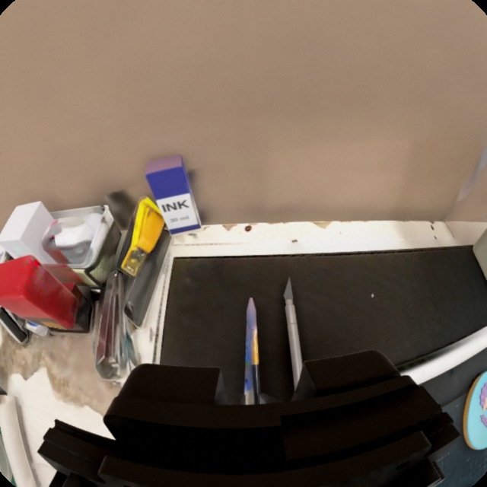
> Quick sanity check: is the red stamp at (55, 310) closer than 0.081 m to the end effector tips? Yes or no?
no
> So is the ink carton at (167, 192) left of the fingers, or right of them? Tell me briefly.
I'm going with left.
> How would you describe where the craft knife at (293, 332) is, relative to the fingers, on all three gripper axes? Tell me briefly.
Estimate: 0.037 m to the right, 0.017 m up and 0.055 m forward.
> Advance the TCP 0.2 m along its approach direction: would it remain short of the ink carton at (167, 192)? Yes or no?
no
